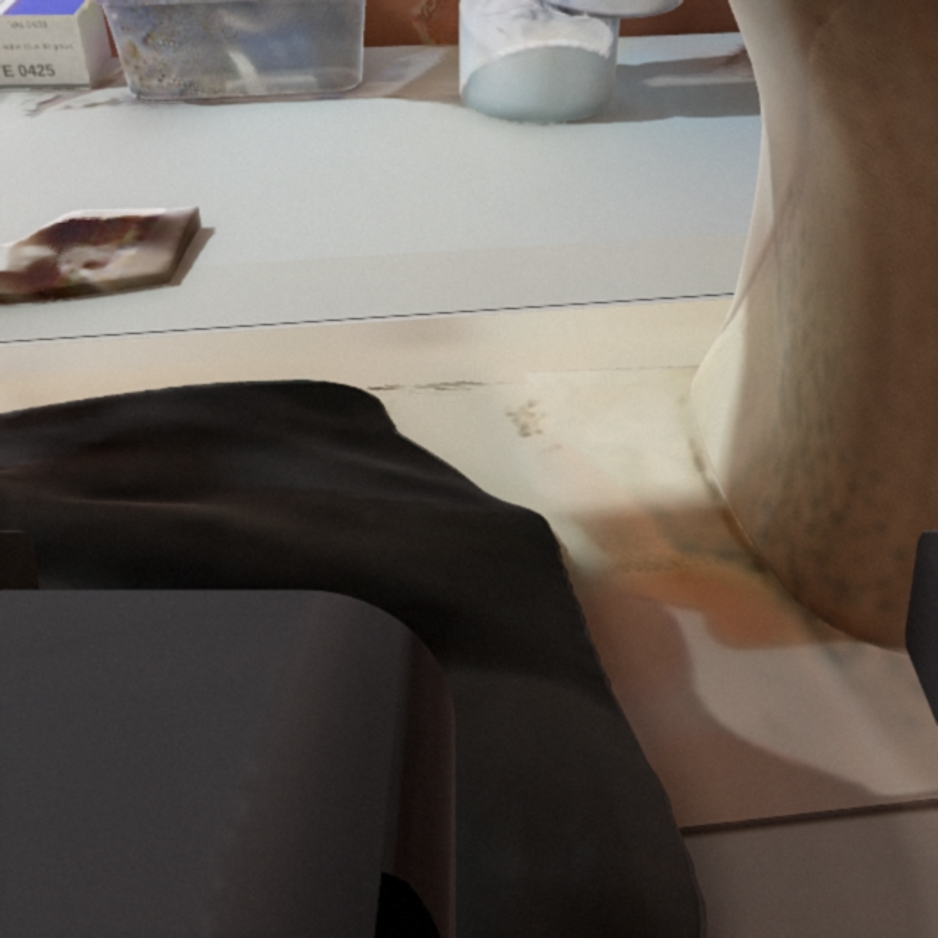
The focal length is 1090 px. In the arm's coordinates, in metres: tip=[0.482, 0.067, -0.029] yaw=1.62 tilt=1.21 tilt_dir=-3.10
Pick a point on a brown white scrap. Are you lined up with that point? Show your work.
Brown white scrap: pixel (72, 238)
Where the gripper would land if lowered straight down: (474, 732)
Offset right in the image ~ -0.127 m
Offset up in the image ~ 0.231 m
Image right, in the arm's axes = (cos(yaw), sin(yaw)) = (cos(1.62), sin(1.62)) = (-0.049, 0.999)
Image up, in the arm's axes = (-sin(yaw), cos(yaw)) = (-0.999, -0.049)
Move = offset right * image right + offset up * image up = -0.127 * (-0.049, 0.999) + 0.231 * (-0.999, -0.049) = (-0.225, -0.138) m
Goal = tip + move = (0.482, 0.067) + (-0.225, -0.138) = (0.257, -0.071) m
Distance to move = sqrt((-0.225)**2 + (-0.138)**2) = 0.264 m
Lined up (within 0.02 m)? 0.264 >= 0.02, so no
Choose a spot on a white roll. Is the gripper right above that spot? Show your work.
White roll: pixel (553, 81)
Where the gripper would land if lowered straight down: (474, 732)
Offset right in the image ~ 0.034 m
Offset up in the image ~ 0.345 m
Image right, in the arm's axes = (cos(yaw), sin(yaw)) = (cos(1.62), sin(1.62)) = (-0.049, 0.999)
Image up, in the arm's axes = (-sin(yaw), cos(yaw)) = (-0.999, -0.049)
Move = offset right * image right + offset up * image up = 0.034 * (-0.049, 0.999) + 0.345 * (-0.999, -0.049) = (-0.346, 0.017) m
Goal = tip + move = (0.482, 0.067) + (-0.346, 0.017) = (0.136, 0.084) m
Distance to move = sqrt((-0.346)**2 + 0.017**2) = 0.346 m
Lined up (within 0.02 m)? 0.346 >= 0.02, so no
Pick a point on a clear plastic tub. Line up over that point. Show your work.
Clear plastic tub: pixel (236, 30)
Where the gripper would land if lowered straight down: (474, 732)
Offset right in the image ~ -0.094 m
Offset up in the image ~ 0.372 m
Image right, in the arm's axes = (cos(yaw), sin(yaw)) = (cos(1.62), sin(1.62)) = (-0.049, 0.999)
Image up, in the arm's axes = (-sin(yaw), cos(yaw)) = (-0.999, -0.049)
Move = offset right * image right + offset up * image up = -0.094 * (-0.049, 0.999) + 0.372 * (-0.999, -0.049) = (-0.367, -0.112) m
Goal = tip + move = (0.482, 0.067) + (-0.367, -0.112) = (0.115, -0.045) m
Distance to move = sqrt((-0.367)**2 + (-0.112)**2) = 0.384 m
Lined up before moving (within 0.02 m)? 0.384 >= 0.02, so no
